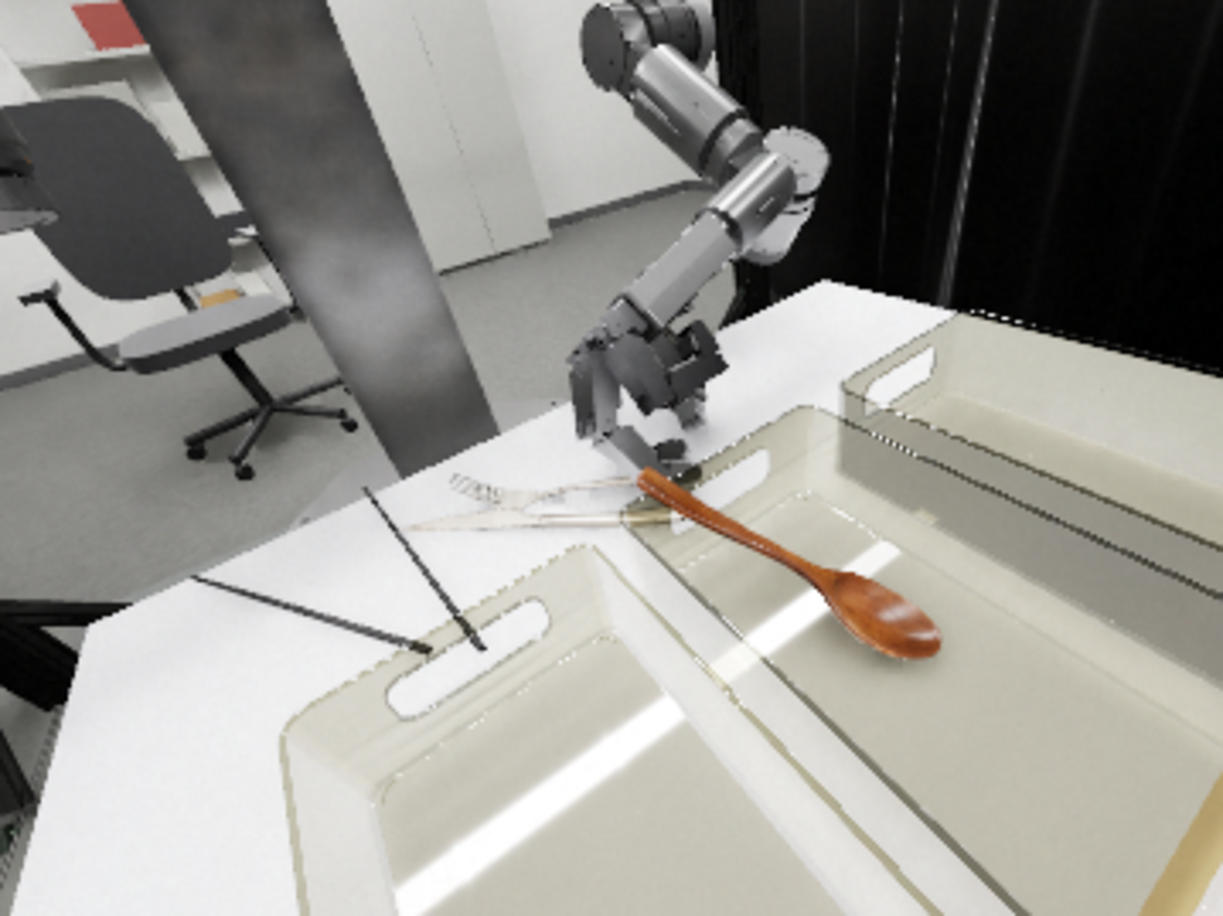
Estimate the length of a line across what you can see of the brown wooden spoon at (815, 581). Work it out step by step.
True size ≈ 18.3 cm
Endpoints: (637, 479), (936, 650)
Size in the image = √((936 - 637)² + (650 - 479)²) = 344 px
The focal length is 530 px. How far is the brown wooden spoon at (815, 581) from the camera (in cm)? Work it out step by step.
Distance = focal length · true size / size in the image = 530 · 18.3 / 344 = 28.2 cm
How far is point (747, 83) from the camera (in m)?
1.345
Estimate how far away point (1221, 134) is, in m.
0.928
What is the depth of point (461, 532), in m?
0.413
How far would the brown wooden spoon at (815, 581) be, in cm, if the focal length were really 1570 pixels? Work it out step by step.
Distance = focal length · true size / size in the image = 1570 · 18.3 / 344 = 83.5 cm
